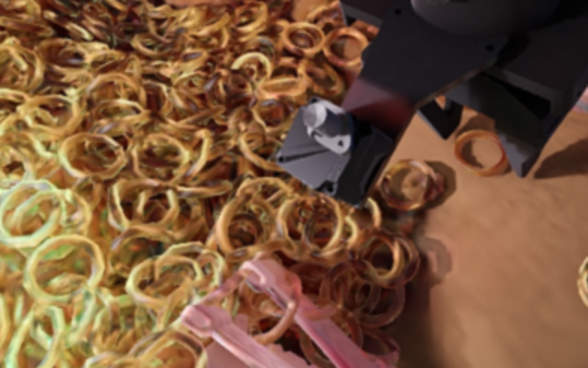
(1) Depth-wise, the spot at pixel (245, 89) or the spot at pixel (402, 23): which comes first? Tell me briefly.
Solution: The spot at pixel (402, 23) sits closer.
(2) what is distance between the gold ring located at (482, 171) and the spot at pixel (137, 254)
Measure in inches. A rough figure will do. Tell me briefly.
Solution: Close to 6 inches.
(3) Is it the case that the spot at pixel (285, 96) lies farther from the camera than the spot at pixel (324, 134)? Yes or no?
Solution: Yes.
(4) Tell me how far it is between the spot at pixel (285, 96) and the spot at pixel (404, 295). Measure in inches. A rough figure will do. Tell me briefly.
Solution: The distance is about 5 inches.
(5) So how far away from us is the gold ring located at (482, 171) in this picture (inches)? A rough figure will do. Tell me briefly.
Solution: It's about 12 inches away.
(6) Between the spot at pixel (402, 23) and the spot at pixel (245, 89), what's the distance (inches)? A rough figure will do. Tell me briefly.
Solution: Straight line: 6 inches.
